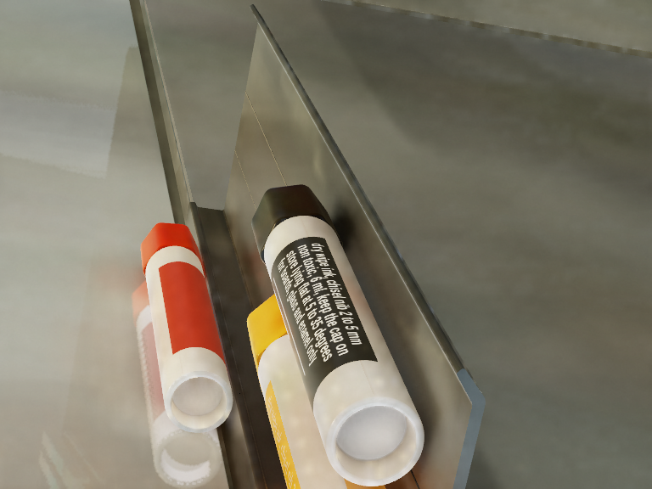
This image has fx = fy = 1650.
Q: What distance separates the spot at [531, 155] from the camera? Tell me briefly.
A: Maybe 0.770 m.
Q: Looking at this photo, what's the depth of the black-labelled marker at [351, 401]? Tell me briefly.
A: I'd say 0.272 m.
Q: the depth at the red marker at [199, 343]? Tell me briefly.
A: About 0.415 m.
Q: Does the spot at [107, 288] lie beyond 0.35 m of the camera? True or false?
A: True
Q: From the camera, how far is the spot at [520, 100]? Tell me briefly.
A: Roughly 0.898 m from the viewpoint.
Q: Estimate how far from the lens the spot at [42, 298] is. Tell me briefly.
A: Roughly 0.471 m from the viewpoint.
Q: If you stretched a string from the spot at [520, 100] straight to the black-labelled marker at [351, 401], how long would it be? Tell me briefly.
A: Straight line: 0.643 m.
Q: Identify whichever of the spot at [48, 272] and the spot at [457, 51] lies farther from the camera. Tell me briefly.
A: The spot at [457, 51] is the more distant one.
